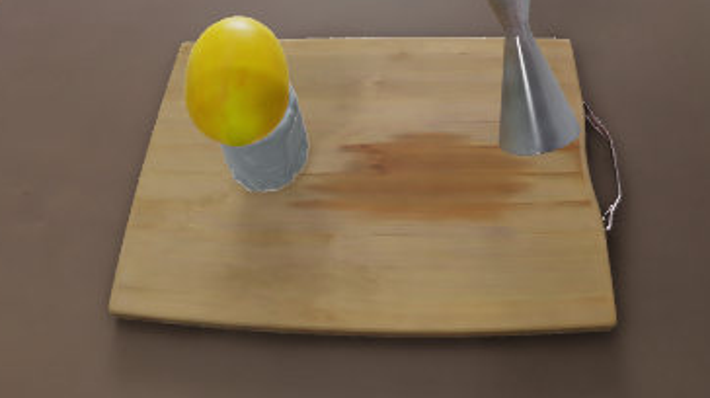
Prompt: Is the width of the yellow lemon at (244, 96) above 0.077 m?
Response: no

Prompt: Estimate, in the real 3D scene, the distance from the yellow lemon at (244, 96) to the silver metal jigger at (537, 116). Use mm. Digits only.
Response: 157

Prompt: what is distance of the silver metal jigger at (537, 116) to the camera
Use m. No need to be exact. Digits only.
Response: 0.31

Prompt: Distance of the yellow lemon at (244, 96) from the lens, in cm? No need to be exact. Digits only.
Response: 32

